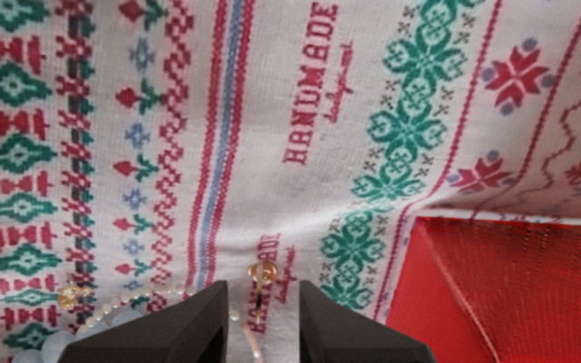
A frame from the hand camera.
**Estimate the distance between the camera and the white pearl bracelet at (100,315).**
201 mm

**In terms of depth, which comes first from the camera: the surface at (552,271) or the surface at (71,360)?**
the surface at (71,360)

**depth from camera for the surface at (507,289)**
181 mm

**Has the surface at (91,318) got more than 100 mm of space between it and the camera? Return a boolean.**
true

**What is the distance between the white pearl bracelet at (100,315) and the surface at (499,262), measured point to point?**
116 mm

